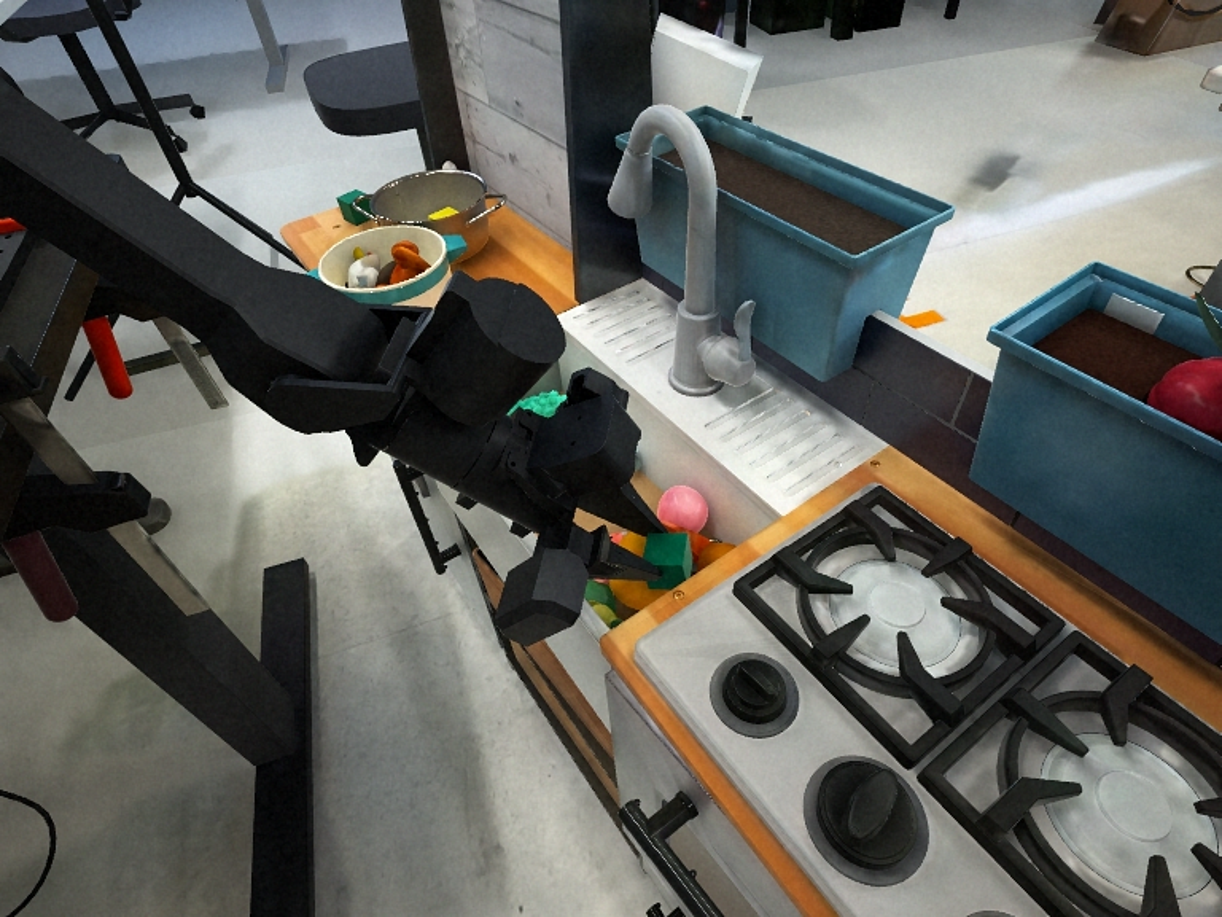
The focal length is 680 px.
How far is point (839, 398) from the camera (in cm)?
56.1
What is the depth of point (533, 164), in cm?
75.3
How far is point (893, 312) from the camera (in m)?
0.51
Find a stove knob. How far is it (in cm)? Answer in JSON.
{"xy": [847, 804], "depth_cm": 33.4}
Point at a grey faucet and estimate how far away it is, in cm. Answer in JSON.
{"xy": [719, 365], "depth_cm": 53.8}
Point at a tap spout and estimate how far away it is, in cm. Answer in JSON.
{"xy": [637, 153], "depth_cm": 52.2}
